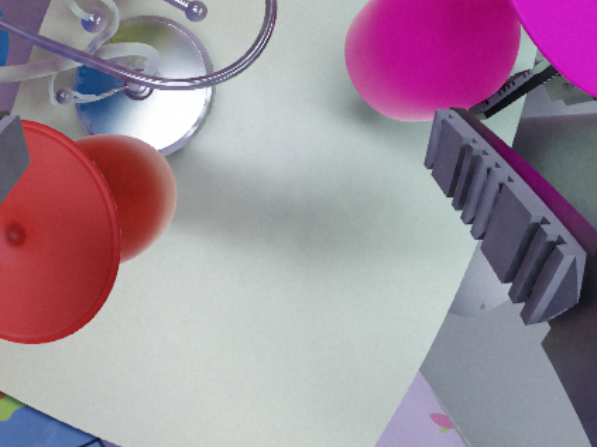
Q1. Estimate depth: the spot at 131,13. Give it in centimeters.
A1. 38.8 cm

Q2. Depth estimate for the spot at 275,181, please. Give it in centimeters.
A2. 43.6 cm

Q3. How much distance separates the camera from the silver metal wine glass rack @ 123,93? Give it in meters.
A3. 0.386 m

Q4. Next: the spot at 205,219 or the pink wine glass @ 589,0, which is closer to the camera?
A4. the pink wine glass @ 589,0

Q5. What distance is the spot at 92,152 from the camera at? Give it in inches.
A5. 7.7 in

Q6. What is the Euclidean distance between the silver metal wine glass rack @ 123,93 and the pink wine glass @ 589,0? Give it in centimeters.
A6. 39.4 cm

